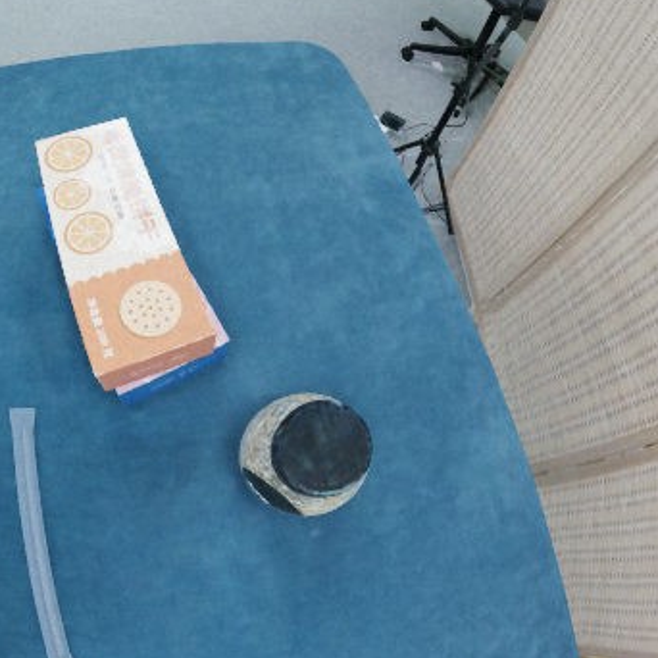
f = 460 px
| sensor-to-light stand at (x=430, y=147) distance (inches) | 49.5 |
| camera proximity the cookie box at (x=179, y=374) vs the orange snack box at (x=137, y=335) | orange snack box |
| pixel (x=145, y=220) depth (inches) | 12.6 |
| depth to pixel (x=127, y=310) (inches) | 11.5 |
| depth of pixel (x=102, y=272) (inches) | 11.6 |
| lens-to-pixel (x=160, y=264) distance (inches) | 12.2 |
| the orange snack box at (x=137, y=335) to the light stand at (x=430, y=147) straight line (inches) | 46.8 |
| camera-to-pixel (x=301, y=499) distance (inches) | 11.8 |
